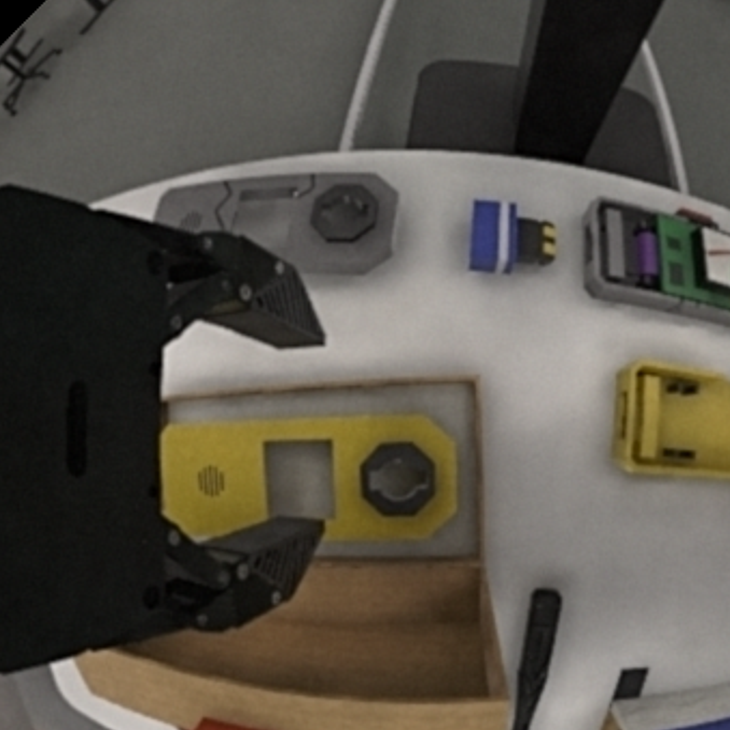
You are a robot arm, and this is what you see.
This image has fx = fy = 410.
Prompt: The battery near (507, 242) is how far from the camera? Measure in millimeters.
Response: 239 millimeters, roughly.

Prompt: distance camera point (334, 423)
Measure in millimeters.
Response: Roughly 232 millimeters.

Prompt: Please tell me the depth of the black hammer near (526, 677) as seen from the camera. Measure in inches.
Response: Approximately 7.7 inches.

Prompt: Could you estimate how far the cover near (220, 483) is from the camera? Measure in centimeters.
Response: About 23.5 centimeters.

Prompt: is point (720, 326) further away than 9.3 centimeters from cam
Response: yes

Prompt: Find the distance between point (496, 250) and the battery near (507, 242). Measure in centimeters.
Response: roughly 1.0 centimeters

